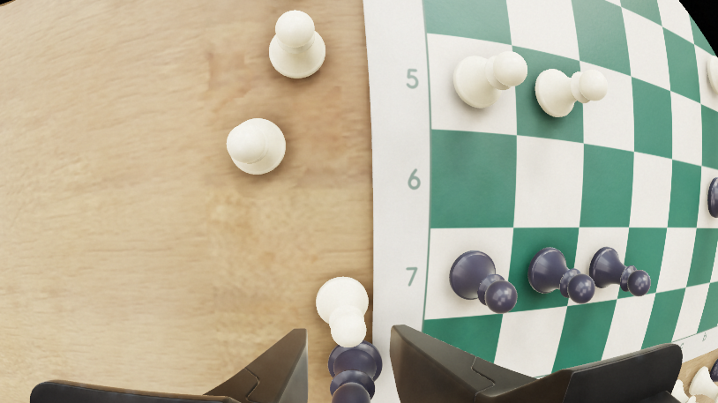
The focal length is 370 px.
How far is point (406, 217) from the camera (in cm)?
13.7
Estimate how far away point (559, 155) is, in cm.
13.0
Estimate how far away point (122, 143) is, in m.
0.132
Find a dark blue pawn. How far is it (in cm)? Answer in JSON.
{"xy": [474, 270], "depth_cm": 12.9}
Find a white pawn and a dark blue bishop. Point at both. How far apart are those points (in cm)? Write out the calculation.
White pawn: pixel (342, 311), depth ≈ 12.4 cm
Dark blue bishop: pixel (358, 368), depth ≈ 13.6 cm
Offset in the image plane ≈ 2.6 cm
Depth offset = 13.6 - 12.4 = 1.2 cm
Distance = √(offset in the image plane² + depth offset²) = √(2.6² + 1.2²) = 2.9 cm
